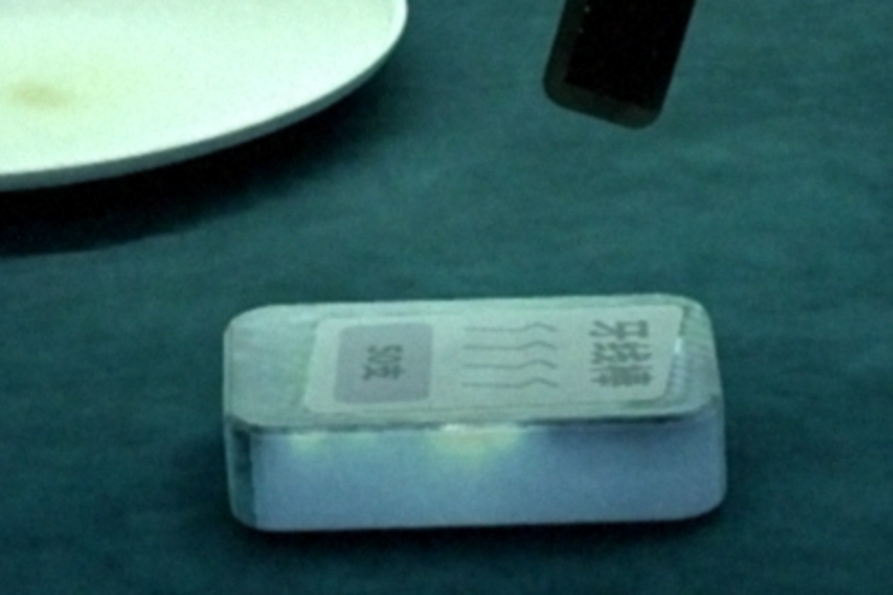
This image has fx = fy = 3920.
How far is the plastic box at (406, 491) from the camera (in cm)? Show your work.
True span ~ 9.6 cm
Endpoints: (230, 496), (725, 483)
Span in pixels = sqrt((725 - 230)**2 + (496 - 483)**2) = 495 px
Depth = focal length * true span / span in pixels = 3920 * 9.6 / 495 = 76.0 cm
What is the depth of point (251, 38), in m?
1.016
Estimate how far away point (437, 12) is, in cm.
104.4
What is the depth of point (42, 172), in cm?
89.8
